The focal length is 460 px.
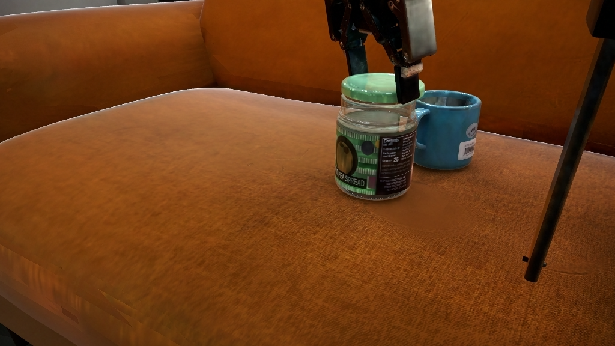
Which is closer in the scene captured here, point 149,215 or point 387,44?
point 387,44

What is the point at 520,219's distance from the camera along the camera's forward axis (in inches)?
18.12

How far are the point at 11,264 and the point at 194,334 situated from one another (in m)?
0.285

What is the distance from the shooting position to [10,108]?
705 millimetres

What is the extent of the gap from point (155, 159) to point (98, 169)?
0.228 feet

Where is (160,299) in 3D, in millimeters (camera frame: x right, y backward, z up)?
(-135, -420, -116)

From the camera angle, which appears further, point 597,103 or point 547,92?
point 547,92

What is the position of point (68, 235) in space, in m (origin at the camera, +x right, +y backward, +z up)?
(-0.263, -0.504, -0.069)

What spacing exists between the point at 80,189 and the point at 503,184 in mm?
503

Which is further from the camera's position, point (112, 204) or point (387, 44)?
point (112, 204)

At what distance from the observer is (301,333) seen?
0.363 metres

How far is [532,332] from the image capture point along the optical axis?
332 mm

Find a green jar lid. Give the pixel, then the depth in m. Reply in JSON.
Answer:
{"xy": [386, 94], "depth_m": 0.435}

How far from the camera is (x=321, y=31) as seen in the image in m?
0.859

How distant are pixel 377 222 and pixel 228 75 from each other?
646 millimetres

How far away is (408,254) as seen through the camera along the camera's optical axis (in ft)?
1.344

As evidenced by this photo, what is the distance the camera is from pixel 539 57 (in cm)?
67.1

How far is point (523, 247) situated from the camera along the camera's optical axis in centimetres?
41.6
